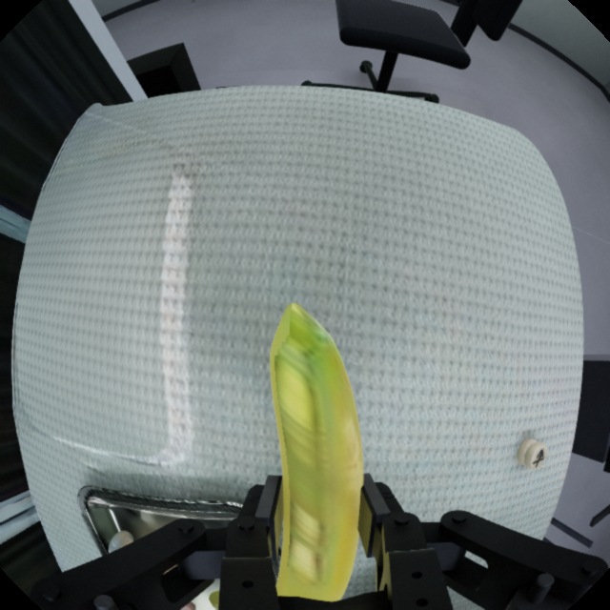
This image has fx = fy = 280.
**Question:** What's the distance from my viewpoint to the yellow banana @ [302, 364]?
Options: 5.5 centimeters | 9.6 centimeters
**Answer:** 9.6 centimeters

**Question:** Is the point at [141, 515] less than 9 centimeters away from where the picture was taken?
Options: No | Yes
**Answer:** No

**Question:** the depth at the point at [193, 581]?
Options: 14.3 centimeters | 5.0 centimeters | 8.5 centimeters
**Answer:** 5.0 centimeters

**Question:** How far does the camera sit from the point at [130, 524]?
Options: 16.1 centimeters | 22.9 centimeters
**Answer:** 16.1 centimeters

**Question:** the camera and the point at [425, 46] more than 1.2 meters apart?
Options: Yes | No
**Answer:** No

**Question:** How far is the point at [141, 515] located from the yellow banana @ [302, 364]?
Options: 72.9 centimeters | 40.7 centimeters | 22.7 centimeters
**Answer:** 22.7 centimeters

